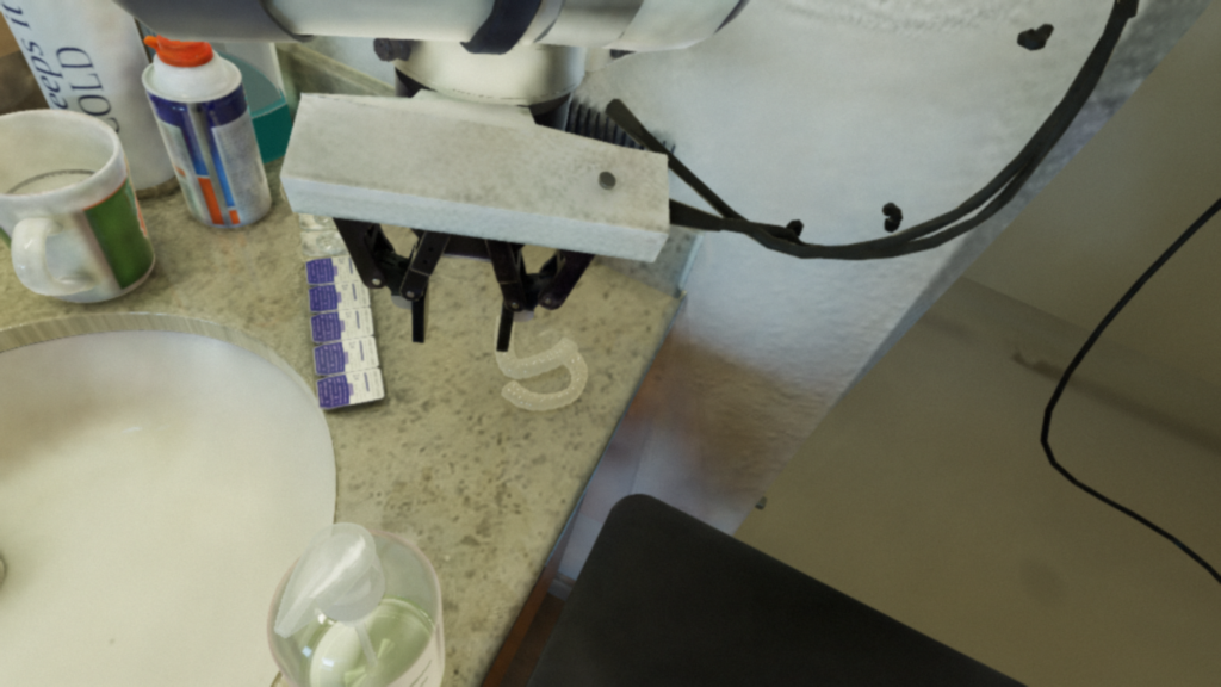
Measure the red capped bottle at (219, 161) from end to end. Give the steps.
Real size ~ 13.3 cm
Edges: (188, 68), (241, 226)
Size in the image = sqrt((241 - 188)**2 + (226 - 68)**2) = 167 px
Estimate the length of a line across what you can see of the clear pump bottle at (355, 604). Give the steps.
Real size ~ 7.0 cm
Edges: (270, 604), (442, 604)
Size in the image = 442 - 270 = 172 px
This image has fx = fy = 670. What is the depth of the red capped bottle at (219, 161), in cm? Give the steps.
Depth = focal length * real size / size in the image = 670 * 13.3 / 167 = 53.4 cm
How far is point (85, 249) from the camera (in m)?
0.456
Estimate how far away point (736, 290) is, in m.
0.601
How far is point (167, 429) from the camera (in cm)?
57.1
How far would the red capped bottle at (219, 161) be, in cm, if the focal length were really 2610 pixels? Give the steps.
Depth = focal length * real size / size in the image = 2610 * 13.3 / 167 = 207.9 cm
